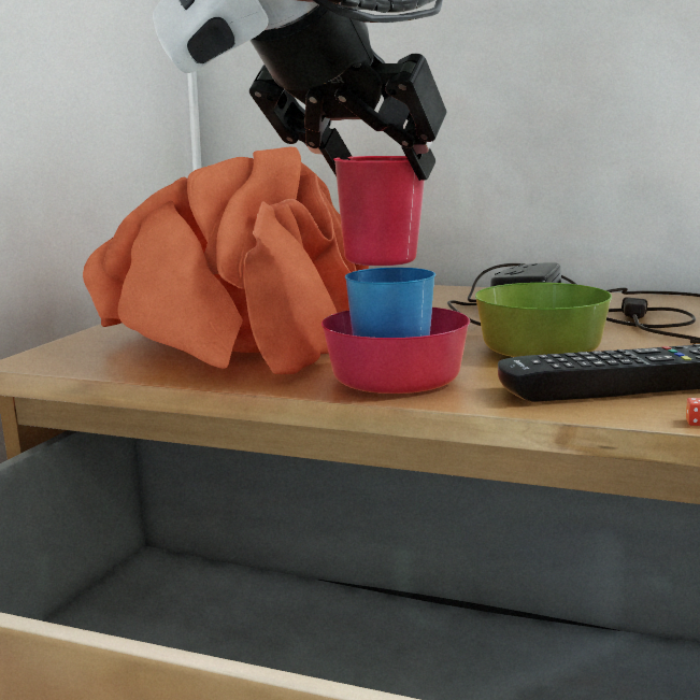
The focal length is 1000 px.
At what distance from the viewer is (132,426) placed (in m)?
0.86

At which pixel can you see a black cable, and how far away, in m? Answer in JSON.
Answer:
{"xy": [629, 303], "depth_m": 0.990}

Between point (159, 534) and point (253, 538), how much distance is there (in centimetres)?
11.3

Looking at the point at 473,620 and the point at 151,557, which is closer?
the point at 473,620

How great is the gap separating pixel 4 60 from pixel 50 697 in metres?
0.70

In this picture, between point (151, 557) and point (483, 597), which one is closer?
point (483, 597)

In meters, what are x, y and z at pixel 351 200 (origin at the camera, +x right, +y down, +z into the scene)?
(0.001, -0.114, 0.762)

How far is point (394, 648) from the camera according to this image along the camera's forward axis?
86.2 cm

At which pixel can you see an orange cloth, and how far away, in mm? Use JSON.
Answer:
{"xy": [281, 227], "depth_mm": 943}

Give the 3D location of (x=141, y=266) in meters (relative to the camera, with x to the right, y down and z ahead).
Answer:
(-0.187, -0.075, 0.892)

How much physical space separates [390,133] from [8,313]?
0.52 metres

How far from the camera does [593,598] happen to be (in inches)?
34.85

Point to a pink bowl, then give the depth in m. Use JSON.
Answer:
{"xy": [391, 369], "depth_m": 0.750}

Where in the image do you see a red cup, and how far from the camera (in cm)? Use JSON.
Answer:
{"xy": [381, 227], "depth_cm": 75.9}

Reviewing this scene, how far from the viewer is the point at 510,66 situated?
1.16 meters

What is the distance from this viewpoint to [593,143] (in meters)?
1.15

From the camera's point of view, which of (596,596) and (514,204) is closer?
(596,596)

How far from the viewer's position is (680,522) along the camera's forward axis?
2.753 feet

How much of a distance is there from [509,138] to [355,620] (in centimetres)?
59.6

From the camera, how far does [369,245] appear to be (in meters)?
0.77

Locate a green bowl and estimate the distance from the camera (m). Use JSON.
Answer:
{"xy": [528, 330], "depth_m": 0.834}

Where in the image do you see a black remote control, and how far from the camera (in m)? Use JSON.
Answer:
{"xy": [676, 376], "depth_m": 0.741}

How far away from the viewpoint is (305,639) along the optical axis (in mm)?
881
